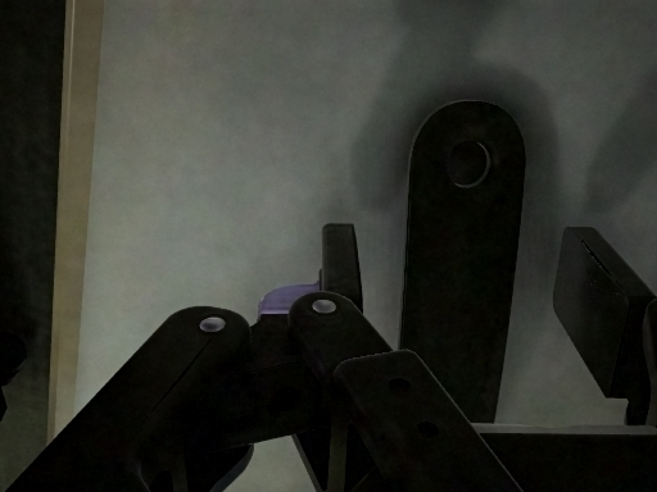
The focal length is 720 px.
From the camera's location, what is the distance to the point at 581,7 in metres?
0.145

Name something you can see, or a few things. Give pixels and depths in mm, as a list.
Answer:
- black spoon (472, 231): 159 mm

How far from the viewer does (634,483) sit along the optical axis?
3.44 inches

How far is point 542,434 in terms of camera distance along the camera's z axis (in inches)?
3.78

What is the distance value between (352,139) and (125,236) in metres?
0.061

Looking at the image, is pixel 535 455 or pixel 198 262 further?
pixel 198 262

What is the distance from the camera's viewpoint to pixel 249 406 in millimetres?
118

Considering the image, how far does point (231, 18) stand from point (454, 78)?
0.048 meters

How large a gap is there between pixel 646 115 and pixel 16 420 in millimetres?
867

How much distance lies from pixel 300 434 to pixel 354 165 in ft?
0.216

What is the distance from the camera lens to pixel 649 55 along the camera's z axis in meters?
0.151

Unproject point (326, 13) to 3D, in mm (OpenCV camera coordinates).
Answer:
(0, -47, 145)

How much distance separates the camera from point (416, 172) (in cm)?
15.5

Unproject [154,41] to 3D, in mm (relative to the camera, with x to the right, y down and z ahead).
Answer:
(-36, -42, 148)

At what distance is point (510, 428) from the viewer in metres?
0.098

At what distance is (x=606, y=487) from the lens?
0.087 meters

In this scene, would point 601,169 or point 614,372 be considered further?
point 601,169

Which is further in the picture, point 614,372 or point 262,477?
point 262,477
